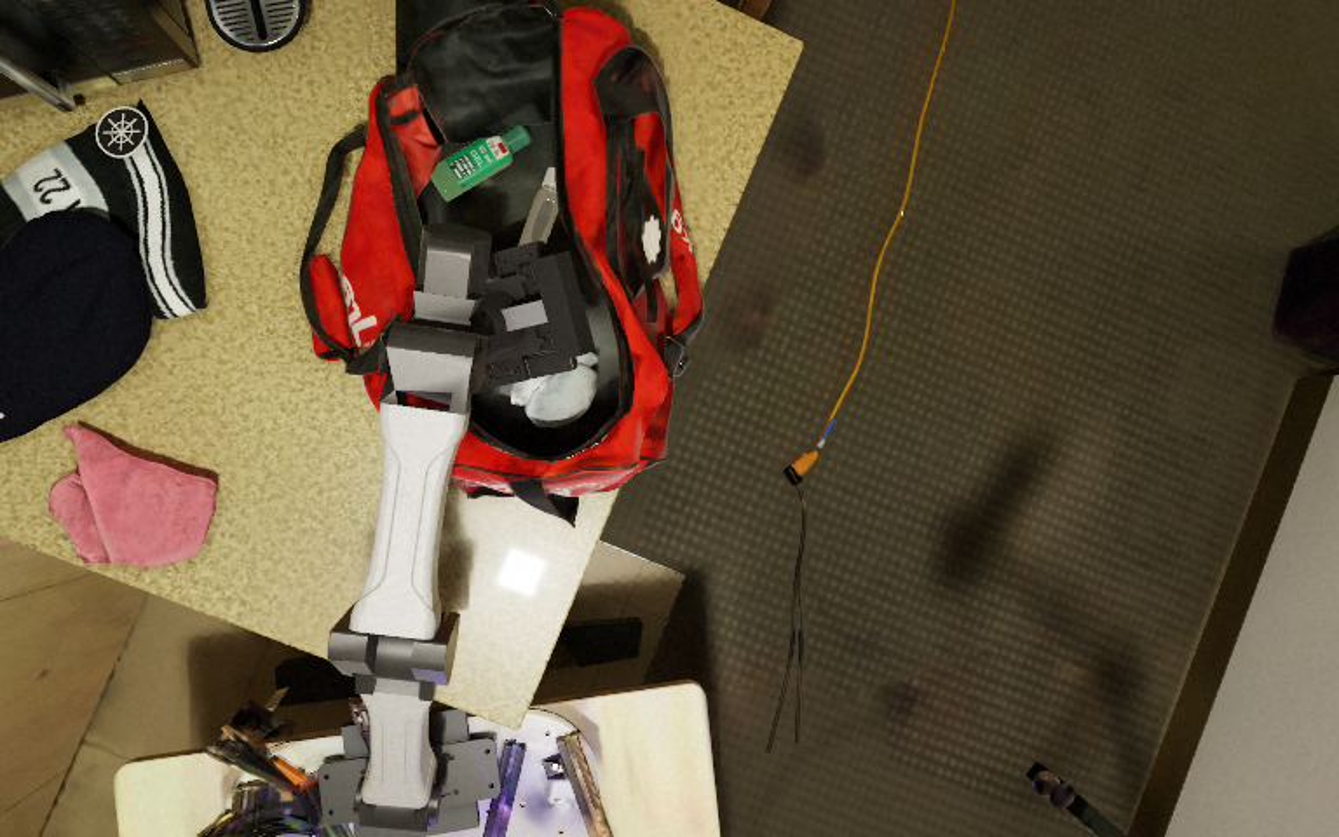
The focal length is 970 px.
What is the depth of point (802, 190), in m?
2.01
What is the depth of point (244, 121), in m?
1.05
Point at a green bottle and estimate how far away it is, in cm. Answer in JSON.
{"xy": [475, 164], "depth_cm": 104.6}
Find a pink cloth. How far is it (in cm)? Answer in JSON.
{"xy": [152, 517], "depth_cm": 100.3}
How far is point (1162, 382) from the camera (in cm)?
210.1
